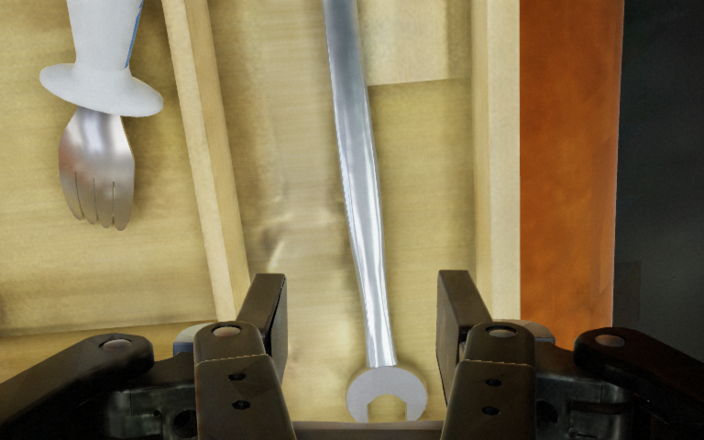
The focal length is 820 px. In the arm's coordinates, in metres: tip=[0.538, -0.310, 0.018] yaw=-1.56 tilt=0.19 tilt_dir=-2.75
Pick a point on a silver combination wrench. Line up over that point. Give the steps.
Silver combination wrench: pixel (369, 218)
Where the gripper would land: (347, 206)
Gap right in the picture ≈ 0.007 m
Gap up in the picture ≈ -0.004 m
Picture right, in the arm's axes = (cos(yaw), sin(yaw)) = (cos(-1.56), sin(-1.56)) = (0.011, -1.000)
Picture up, in the arm's axes = (-sin(yaw), cos(yaw)) = (1.000, 0.011)
Move = gap right * picture right + gap up * picture up = 0.007 * (0.011, -1.000) + (-0.004) * (1.000, 0.011) = (-0.004, -0.007) m
Goal = tip + move = (0.538, -0.310) + (-0.004, -0.007) = (0.534, -0.317) m
Length of the move = sqrt((-0.004)^2 + (-0.007)^2) = 0.008 m
Already lined up (within 0.02 m)? 0.008 < 0.02, so yes
